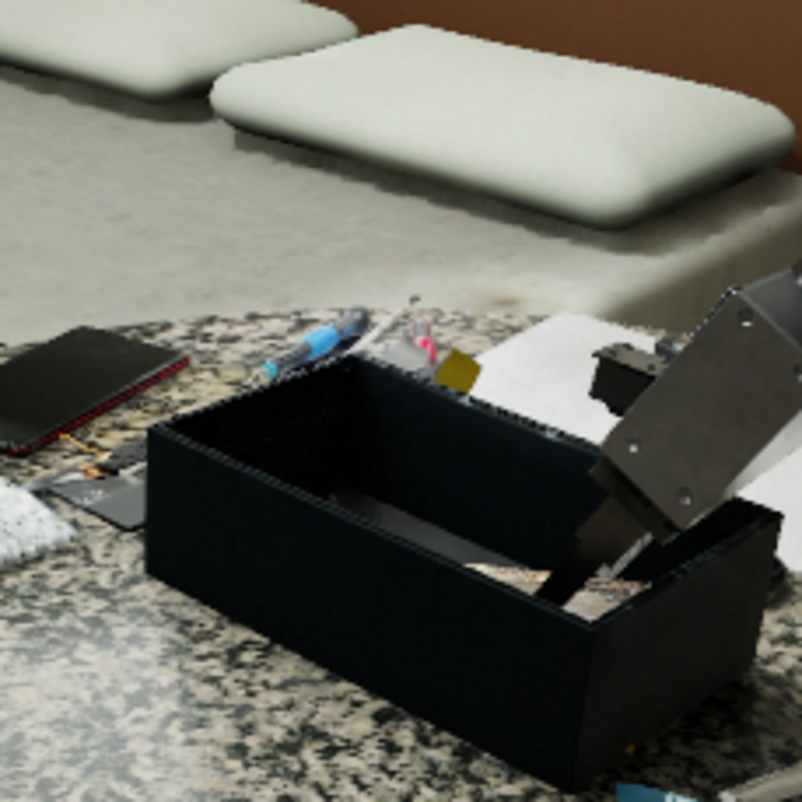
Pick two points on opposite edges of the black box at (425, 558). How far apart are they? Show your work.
Physical size ~ 26.3 cm
Edges: (147, 452), (735, 676)
Size in pixels = sqrt((735 - 147)**2 + (676 - 452)**2) = 629 px
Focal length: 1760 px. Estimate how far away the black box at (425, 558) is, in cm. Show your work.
Distance = focal length * physical size / size in pixels = 1760 * 26.3 / 629 = 73.6 cm
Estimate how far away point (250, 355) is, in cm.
101.9
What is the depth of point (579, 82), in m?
2.10
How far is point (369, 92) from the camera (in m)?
2.06
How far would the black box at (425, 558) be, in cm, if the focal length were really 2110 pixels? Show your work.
Distance = focal length * physical size / size in pixels = 2110 * 26.3 / 629 = 88.2 cm
